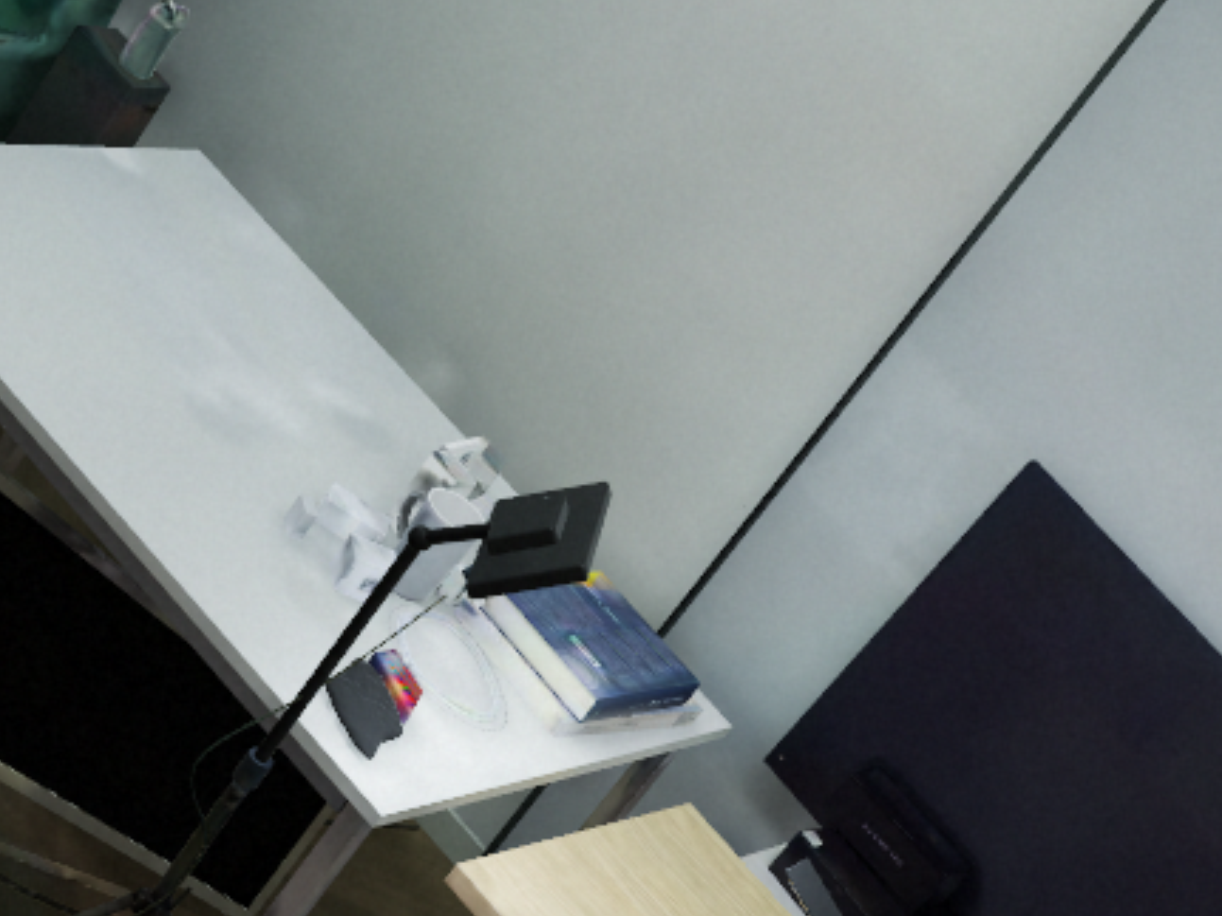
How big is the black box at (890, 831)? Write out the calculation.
Real size ~ 21.3 cm
Edge pixels: (844, 782), (949, 893)
Apparent size = sqrt((949 - 844)**2 + (893 - 782)**2) = 153 px
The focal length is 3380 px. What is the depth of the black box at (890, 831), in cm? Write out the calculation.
Depth = focal length * real size / apparent size = 3380 * 21.3 / 153 = 470.5 cm
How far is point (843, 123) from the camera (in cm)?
485.2
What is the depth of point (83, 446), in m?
4.121
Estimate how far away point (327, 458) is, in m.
4.474
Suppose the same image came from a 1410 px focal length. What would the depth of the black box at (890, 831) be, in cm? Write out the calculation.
Depth = focal length * real size / apparent size = 1410 * 21.3 / 153 = 196.3 cm
